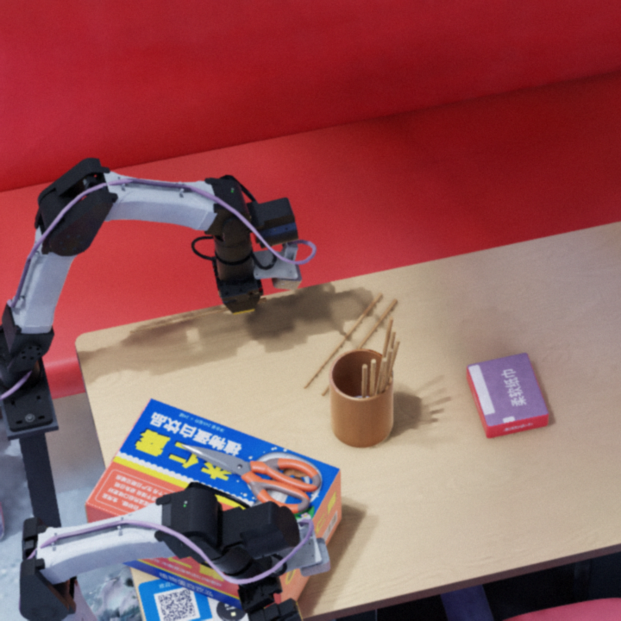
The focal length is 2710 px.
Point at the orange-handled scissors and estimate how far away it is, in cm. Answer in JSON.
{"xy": [223, 461], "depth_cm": 406.3}
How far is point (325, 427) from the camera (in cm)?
428.7
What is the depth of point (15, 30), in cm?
460.4
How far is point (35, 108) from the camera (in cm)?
476.9
